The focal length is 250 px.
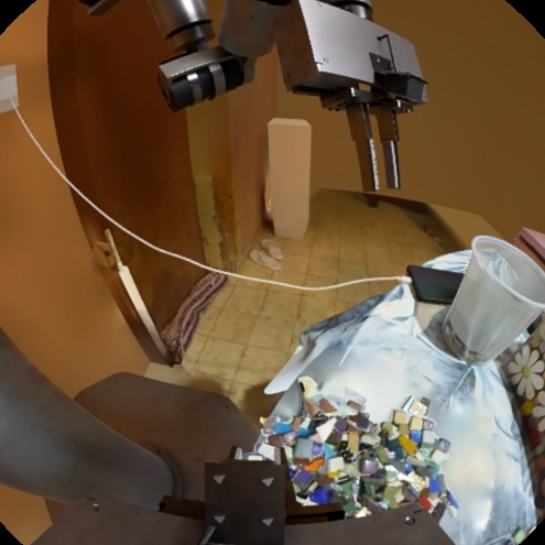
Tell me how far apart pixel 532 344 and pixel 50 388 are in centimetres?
53.6

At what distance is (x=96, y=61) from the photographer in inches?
14.60

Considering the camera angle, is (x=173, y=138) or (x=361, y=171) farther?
(x=173, y=138)

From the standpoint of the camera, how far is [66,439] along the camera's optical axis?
0.514 feet

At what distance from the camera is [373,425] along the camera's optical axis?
17.6 cm

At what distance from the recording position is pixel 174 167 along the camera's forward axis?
1006 mm

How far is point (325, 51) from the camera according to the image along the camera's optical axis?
0.401 ft

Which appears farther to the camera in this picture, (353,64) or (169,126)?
(169,126)

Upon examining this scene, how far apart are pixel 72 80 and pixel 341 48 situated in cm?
64.1

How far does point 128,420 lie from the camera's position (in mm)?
500

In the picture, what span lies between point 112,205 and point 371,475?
79.9 centimetres

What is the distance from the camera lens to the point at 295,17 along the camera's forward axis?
0.113m

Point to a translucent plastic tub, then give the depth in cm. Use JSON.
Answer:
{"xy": [484, 318], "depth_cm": 18.4}

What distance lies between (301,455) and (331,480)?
33mm

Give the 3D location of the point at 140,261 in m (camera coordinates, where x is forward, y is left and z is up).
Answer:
(0.796, 0.463, 0.041)

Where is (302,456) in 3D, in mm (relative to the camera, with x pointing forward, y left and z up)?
(159, -24, -144)

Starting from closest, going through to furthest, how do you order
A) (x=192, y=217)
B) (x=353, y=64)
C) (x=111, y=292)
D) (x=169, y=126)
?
(x=353, y=64) < (x=111, y=292) < (x=169, y=126) < (x=192, y=217)

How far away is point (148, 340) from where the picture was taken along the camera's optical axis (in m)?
0.921
